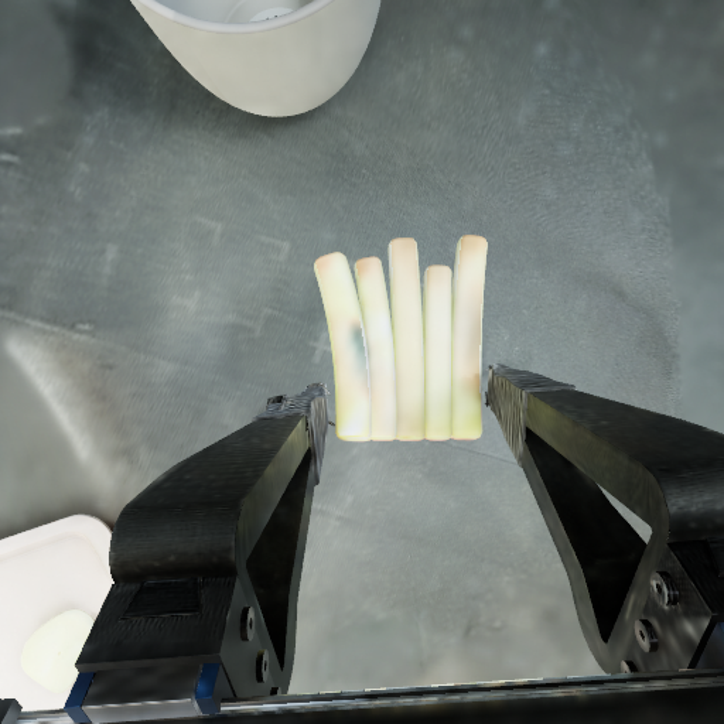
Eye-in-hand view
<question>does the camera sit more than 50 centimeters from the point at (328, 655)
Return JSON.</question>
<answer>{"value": false}</answer>
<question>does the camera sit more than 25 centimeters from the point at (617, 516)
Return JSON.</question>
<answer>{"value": false}</answer>
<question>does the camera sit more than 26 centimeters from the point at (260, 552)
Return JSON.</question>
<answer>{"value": false}</answer>
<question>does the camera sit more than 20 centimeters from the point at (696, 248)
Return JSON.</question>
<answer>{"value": true}</answer>
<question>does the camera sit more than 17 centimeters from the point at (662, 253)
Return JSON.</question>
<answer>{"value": true}</answer>
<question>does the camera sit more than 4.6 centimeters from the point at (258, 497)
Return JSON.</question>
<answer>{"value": true}</answer>
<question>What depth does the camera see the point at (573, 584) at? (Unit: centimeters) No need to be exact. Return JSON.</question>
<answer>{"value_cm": 11}</answer>
